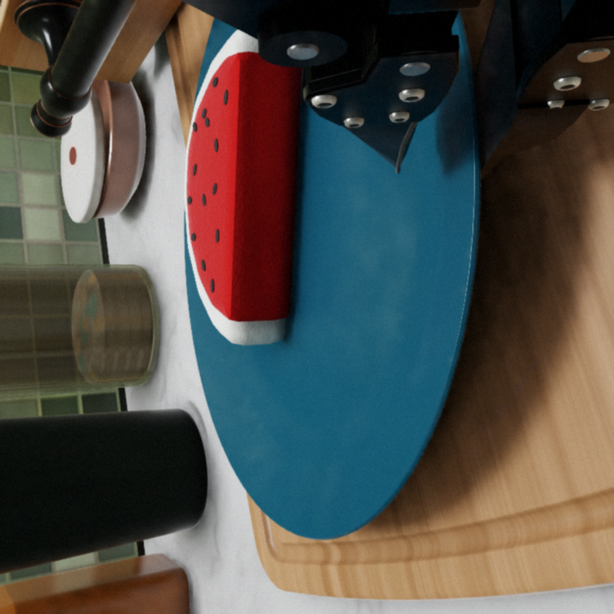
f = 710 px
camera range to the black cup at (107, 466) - 42.4 centimetres.
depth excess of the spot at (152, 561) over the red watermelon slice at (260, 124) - 22.0 centimetres.
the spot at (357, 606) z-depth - 31.7 centimetres.
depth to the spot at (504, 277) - 22.0 centimetres.
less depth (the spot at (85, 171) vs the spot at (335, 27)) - The spot at (335, 27).
